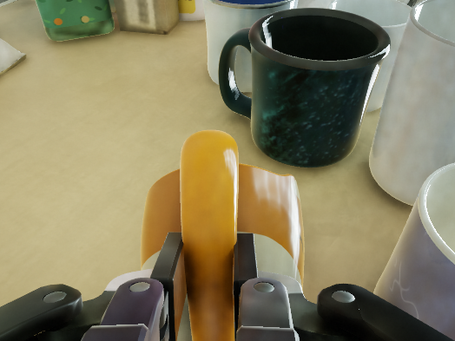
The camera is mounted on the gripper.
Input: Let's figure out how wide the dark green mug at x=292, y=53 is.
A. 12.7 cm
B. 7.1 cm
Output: A.
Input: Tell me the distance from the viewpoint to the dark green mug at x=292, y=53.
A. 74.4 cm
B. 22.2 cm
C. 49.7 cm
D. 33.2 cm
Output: D.
